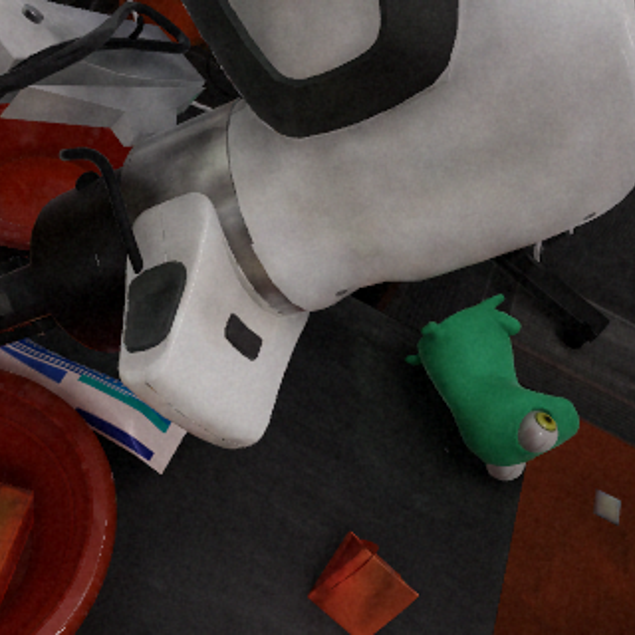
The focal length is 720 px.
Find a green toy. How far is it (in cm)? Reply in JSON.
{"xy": [532, 421], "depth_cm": 47.1}
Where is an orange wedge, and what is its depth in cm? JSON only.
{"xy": [354, 592], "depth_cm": 41.5}
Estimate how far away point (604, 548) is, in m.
1.389
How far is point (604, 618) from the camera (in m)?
1.303
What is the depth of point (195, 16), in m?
0.222
